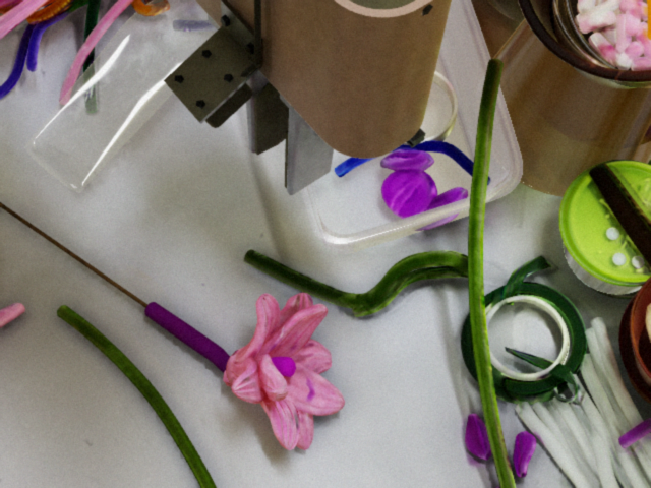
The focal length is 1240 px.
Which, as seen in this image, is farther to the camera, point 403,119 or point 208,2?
point 208,2

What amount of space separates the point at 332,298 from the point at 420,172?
3.49 inches

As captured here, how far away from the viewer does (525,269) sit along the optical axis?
701 mm

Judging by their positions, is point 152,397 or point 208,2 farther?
point 152,397

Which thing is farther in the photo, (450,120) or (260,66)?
(450,120)

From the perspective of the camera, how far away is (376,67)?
18.06 inches

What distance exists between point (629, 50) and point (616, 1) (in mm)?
24

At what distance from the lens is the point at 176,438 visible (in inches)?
26.31

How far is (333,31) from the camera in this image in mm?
451

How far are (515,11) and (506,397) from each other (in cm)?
23.0

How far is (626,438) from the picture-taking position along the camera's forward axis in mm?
652

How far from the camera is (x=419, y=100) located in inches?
19.53

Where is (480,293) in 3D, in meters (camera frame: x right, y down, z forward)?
(0.082, 0.026, 0.656)

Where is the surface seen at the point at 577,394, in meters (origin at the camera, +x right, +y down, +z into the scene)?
(0.137, 0.082, 0.672)

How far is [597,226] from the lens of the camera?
2.182 ft

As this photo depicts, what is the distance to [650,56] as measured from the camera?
1.828 feet

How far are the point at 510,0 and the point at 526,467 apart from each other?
271 mm
